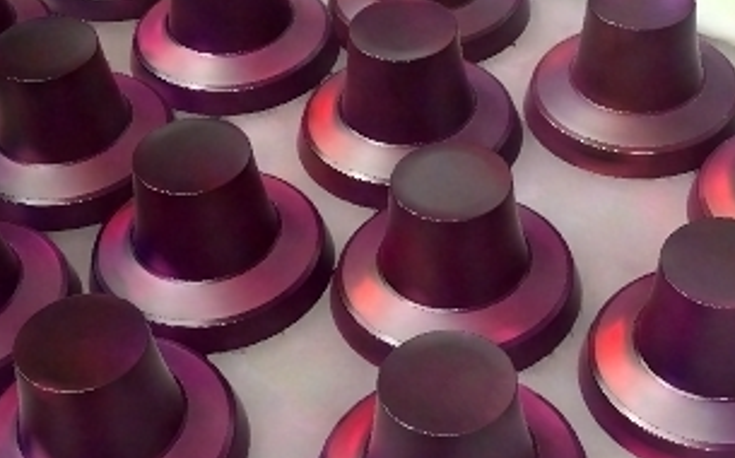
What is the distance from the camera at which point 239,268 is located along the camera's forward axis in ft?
1.569

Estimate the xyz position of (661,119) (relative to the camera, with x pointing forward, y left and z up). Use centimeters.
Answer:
(52.0, -9.9, 3.7)

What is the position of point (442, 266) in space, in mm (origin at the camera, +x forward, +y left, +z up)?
(453, -22, -11)

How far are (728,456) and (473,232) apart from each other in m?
0.095

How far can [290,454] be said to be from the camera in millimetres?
445

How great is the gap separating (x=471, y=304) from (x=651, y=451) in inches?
2.73

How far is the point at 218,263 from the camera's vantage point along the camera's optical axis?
18.68 inches

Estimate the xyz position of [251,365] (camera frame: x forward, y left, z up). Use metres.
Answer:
(0.471, 0.035, -0.041)

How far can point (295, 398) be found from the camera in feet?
1.509

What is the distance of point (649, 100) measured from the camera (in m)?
0.519

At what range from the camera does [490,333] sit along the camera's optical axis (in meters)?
0.457

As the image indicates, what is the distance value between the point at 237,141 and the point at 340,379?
7.9 cm

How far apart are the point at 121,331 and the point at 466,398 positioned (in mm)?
96

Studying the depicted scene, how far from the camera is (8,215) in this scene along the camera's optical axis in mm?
521

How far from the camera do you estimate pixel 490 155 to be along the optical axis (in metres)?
0.462

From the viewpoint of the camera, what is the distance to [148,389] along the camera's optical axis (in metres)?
0.419
